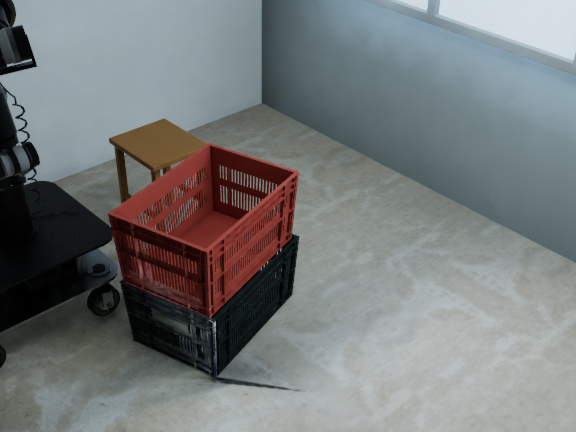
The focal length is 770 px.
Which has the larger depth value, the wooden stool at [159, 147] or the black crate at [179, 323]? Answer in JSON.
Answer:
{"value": "wooden stool"}
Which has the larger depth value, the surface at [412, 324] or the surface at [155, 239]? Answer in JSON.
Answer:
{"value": "surface at [412, 324]"}
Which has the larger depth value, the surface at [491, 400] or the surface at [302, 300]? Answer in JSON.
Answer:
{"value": "surface at [302, 300]"}
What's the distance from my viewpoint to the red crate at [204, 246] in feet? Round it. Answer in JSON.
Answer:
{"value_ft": 10}
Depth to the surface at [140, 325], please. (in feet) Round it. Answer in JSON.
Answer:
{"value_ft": 10}
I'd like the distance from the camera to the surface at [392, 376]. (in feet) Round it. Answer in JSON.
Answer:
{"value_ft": 9}
